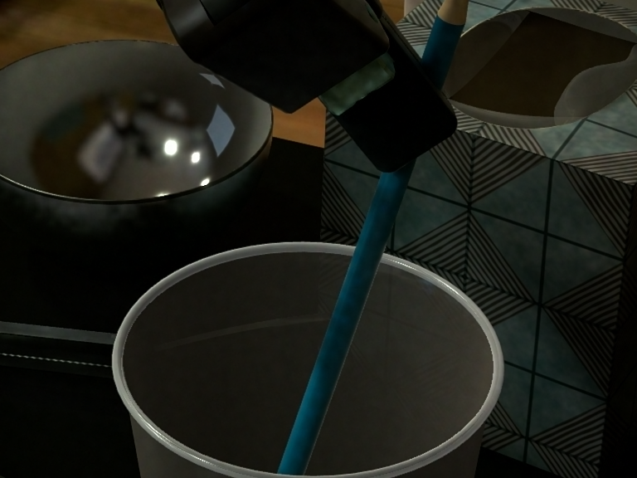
> depth check: the surface at x=70, y=163 vs the surface at x=423, y=82, which is farther
A) the surface at x=70, y=163
B) the surface at x=423, y=82
A) the surface at x=70, y=163
> What's the depth to the surface at x=493, y=168?
A) 124.3 centimeters
B) 72.2 centimeters
B) 72.2 centimeters
> camera to the blue stick at x=391, y=197 distance pls
A) 52.2 centimeters
B) 36.0 centimeters
A) 52.2 centimeters
> what is distance of the surface at x=205, y=91 to the camera
A) 388.7 centimeters
B) 90.8 centimeters
C) 187.8 centimeters
B) 90.8 centimeters
> The surface at x=164, y=175 and the surface at x=518, y=278: which is further from the camera?
A) the surface at x=164, y=175
B) the surface at x=518, y=278
A) the surface at x=164, y=175
